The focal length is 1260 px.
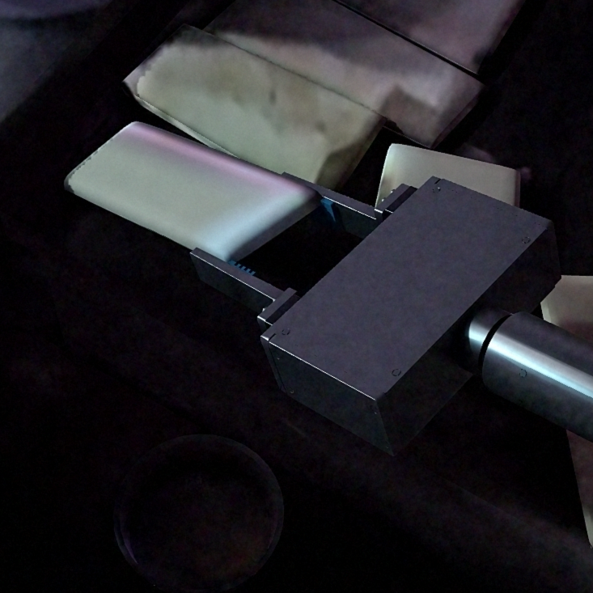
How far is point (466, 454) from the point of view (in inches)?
29.05

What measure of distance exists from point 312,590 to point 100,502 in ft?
0.516

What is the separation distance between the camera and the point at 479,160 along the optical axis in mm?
850

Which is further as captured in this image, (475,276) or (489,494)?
(489,494)

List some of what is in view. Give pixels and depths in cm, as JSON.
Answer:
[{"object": "packet", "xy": [198, 200], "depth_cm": 75.1}, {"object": "small bowl", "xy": [190, 514], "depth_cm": 84.5}]

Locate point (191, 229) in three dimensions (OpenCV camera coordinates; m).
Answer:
(-0.061, -0.039, 0.733)

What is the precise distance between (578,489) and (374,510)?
214 millimetres

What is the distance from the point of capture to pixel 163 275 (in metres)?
0.794

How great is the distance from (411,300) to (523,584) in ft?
1.031

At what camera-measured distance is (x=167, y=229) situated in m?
0.746

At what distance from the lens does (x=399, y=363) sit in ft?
2.005

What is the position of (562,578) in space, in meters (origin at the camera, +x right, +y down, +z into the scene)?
(0.174, 0.184, 0.823)

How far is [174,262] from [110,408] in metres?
0.158

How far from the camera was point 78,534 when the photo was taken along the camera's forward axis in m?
0.858

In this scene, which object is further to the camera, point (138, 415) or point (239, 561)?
point (138, 415)

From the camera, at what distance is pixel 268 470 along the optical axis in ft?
2.730

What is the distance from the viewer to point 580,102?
0.880 meters

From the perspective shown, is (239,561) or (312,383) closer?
(312,383)
